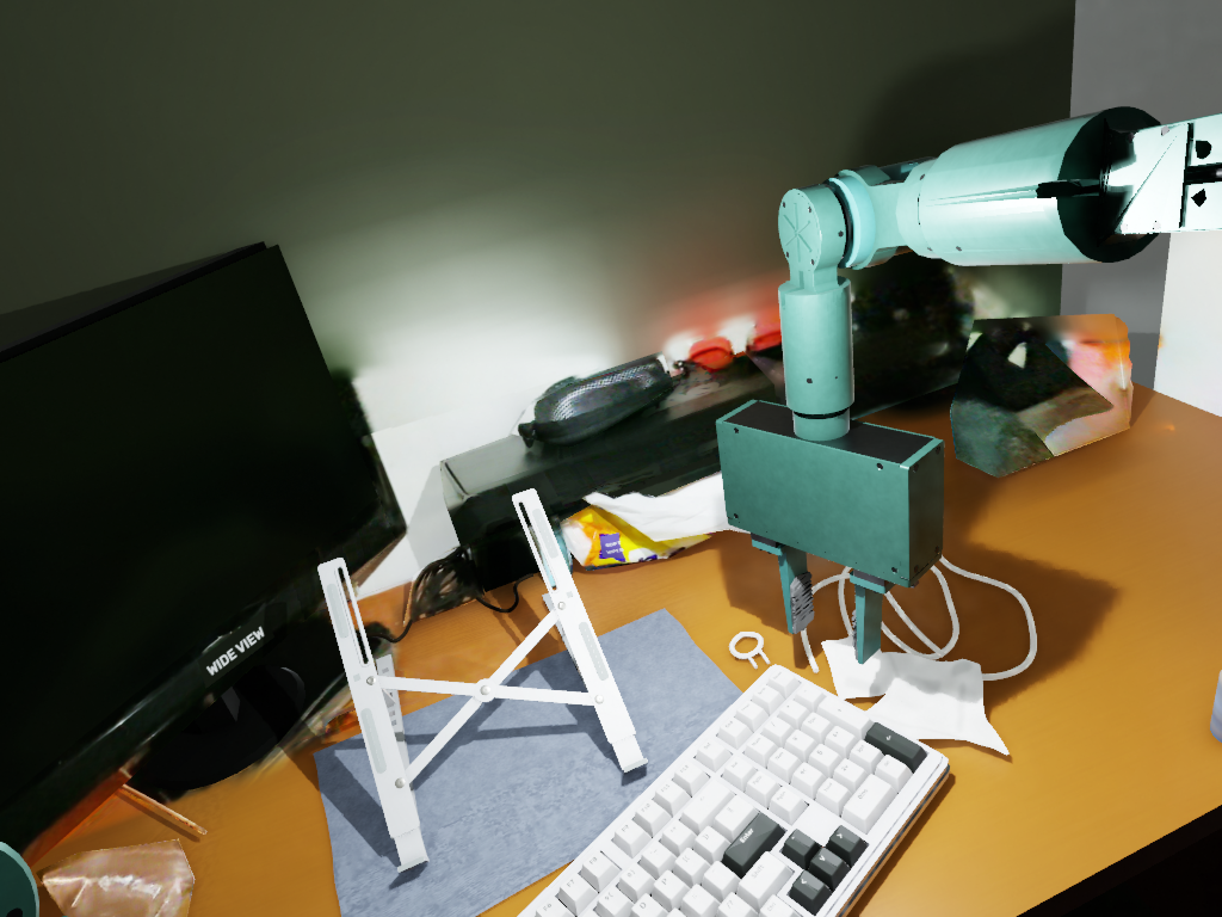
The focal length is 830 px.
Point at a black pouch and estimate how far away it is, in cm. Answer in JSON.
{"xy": [581, 418], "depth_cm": 83.2}
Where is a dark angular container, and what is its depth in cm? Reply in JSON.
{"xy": [1024, 413], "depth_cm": 86.3}
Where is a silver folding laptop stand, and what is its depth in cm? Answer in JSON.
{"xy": [403, 824], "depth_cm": 60.2}
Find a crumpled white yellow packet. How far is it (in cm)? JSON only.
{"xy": [630, 536], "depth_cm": 82.3}
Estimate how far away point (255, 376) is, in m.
0.738
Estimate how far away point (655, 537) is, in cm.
78.6
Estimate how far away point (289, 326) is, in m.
0.765
